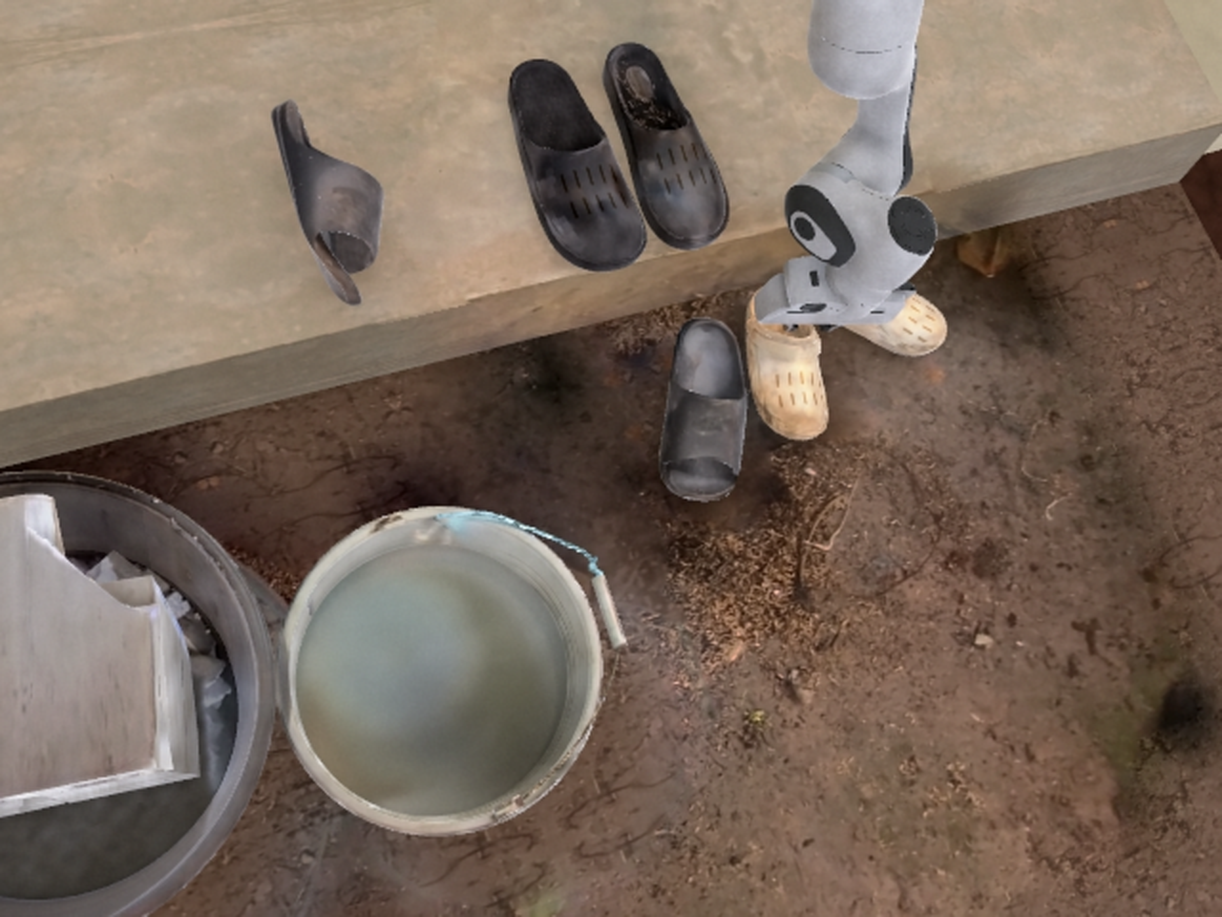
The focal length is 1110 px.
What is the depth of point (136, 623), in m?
0.922
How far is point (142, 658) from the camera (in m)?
0.915
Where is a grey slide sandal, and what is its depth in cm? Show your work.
Pixel: (340, 211)
Edges: (296, 209), (381, 186)
Apparent size = √((381 - 296)² + (209 - 186)²) = 88 px
Real size ≈ 10.2 cm
Distance from the camera = focal length · real size / apparent size = 1110 · 10.2 / 88 = 128.7 cm
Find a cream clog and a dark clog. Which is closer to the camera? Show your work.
Cream clog: at (781, 398), depth ≈ 148.5 cm
Dark clog: at (600, 220), depth ≈ 133.6 cm
Depths: 133.6 < 148.5
Closer to the camera: dark clog
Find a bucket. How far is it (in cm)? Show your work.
Pixel: (409, 684)
Edges: (364, 819), (512, 523)
Apparent size = √((512 - 364)² + (819 - 523)²) = 331 px
Real size ≈ 31.8 cm
Distance from the camera = focal length · real size / apparent size = 1110 · 31.8 / 331 = 106.6 cm
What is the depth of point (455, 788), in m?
1.136
